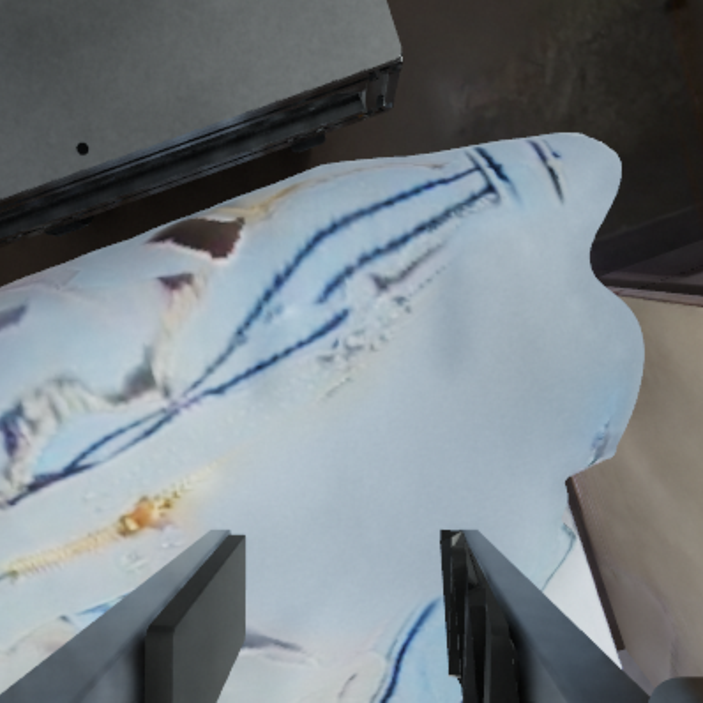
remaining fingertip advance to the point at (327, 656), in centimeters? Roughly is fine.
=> About 6 cm.
